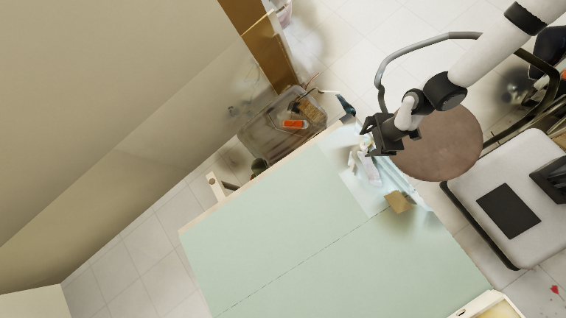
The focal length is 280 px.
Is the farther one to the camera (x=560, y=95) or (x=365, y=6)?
(x=365, y=6)

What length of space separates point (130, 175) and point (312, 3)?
1658mm

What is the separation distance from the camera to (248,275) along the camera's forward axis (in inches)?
32.72

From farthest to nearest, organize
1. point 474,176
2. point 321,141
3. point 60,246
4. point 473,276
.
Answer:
point 60,246 → point 474,176 → point 321,141 → point 473,276

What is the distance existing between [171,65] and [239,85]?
16.90 inches

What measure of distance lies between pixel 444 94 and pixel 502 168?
3.293ft

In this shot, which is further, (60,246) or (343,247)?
(60,246)

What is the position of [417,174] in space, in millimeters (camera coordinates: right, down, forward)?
(530, 60, 1091)

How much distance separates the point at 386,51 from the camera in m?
1.74

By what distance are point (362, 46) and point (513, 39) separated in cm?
144.3

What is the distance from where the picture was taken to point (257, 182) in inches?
35.11

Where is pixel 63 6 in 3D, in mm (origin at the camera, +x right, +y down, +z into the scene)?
(-628, -438, 794)

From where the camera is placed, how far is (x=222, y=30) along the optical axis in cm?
118.2

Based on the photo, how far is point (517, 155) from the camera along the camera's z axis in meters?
1.25

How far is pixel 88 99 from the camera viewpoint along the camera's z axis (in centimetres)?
105.4

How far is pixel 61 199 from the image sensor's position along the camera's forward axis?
1.37 metres

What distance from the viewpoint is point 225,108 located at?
5.267 ft

